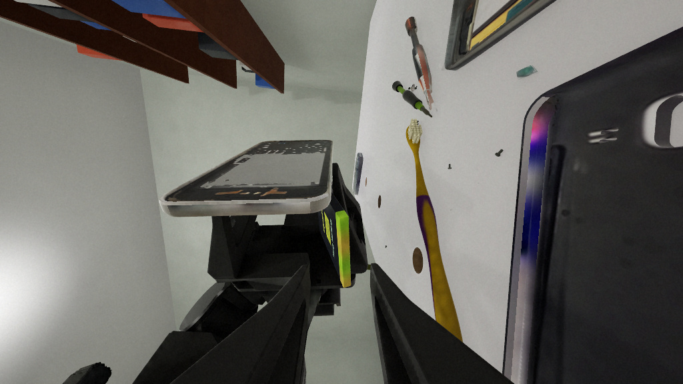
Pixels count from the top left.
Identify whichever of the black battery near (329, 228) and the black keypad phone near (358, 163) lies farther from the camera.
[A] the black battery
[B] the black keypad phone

B

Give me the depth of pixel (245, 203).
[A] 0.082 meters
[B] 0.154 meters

A

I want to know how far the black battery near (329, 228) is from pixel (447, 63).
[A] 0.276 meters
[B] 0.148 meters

B

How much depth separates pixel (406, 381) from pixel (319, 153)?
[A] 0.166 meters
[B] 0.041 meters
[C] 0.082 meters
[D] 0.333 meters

C

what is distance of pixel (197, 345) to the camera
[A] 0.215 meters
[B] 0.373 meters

B

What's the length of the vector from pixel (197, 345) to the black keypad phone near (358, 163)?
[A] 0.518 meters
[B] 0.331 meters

A

